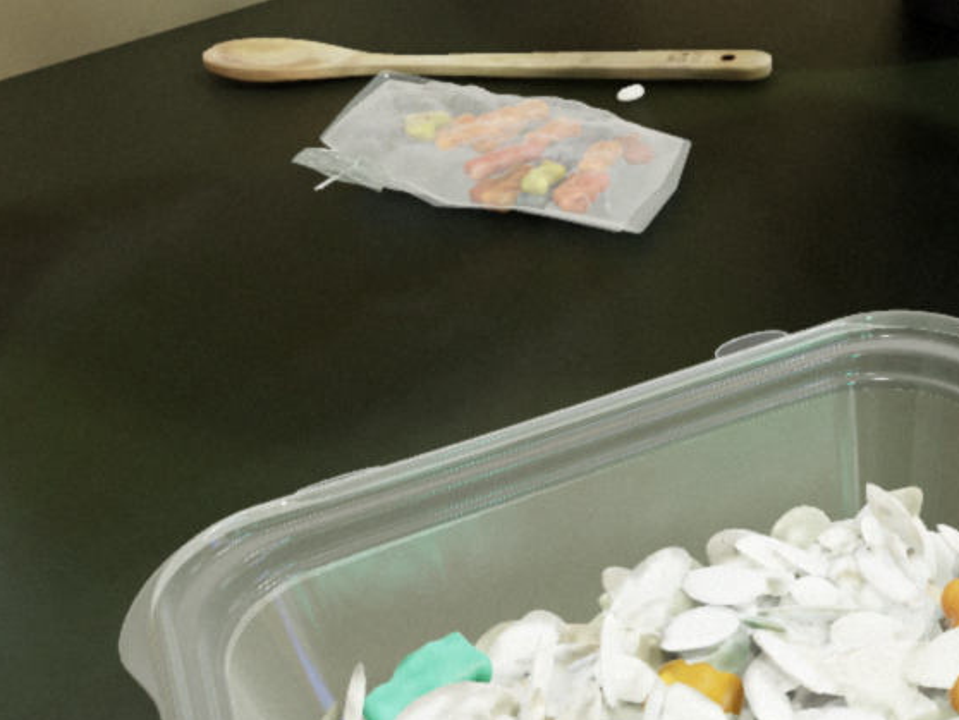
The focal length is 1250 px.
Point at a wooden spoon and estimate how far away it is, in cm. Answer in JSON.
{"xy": [722, 62], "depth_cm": 58.3}
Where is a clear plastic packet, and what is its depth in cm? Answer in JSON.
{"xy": [420, 145], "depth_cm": 51.1}
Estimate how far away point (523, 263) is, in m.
0.460
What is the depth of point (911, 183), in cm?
47.7
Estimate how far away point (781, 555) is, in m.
0.269
